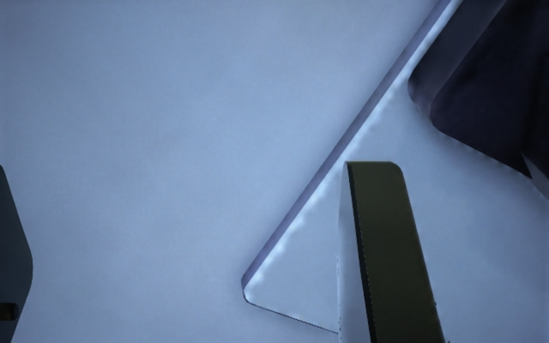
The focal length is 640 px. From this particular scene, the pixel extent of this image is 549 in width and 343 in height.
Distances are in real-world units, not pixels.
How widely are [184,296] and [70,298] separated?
1.24 inches

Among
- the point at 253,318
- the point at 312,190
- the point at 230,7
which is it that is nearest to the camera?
the point at 230,7

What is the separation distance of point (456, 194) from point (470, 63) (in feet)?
0.157

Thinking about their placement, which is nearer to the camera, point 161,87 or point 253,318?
point 161,87

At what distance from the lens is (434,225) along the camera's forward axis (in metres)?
0.181

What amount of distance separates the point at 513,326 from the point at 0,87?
167mm

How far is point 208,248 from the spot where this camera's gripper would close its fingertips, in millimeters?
94

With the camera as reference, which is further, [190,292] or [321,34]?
[190,292]

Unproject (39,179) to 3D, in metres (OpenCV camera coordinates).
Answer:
(-0.058, 0.002, 0.159)

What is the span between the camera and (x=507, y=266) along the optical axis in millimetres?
194

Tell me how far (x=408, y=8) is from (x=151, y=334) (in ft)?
0.386

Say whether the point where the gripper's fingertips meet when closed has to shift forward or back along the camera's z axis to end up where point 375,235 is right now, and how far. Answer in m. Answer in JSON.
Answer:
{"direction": "back", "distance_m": 0.020}

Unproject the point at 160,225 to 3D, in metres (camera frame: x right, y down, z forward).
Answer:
(-0.030, 0.014, 0.172)

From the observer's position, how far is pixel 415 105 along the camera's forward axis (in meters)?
0.156

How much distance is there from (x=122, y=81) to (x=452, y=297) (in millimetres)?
117

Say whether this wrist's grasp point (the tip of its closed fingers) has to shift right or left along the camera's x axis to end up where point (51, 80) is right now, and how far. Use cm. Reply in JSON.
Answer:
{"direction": "left", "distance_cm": 3.8}

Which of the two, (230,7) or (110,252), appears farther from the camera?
(110,252)

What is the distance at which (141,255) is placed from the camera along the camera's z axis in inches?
6.94

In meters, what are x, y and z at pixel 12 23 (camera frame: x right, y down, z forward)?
(-0.057, -0.032, 0.139)

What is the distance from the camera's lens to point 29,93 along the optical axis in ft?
0.484

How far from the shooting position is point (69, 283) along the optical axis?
6.95 inches

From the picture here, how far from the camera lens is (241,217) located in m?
0.176

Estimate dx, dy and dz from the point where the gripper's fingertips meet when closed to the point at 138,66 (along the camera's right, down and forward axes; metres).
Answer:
(-0.019, -0.029, 0.062)

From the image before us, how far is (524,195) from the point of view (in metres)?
0.181

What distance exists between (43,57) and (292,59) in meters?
0.057

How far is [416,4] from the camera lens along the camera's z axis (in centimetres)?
15.3

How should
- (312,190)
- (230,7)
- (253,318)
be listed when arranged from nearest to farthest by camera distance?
1. (230,7)
2. (312,190)
3. (253,318)
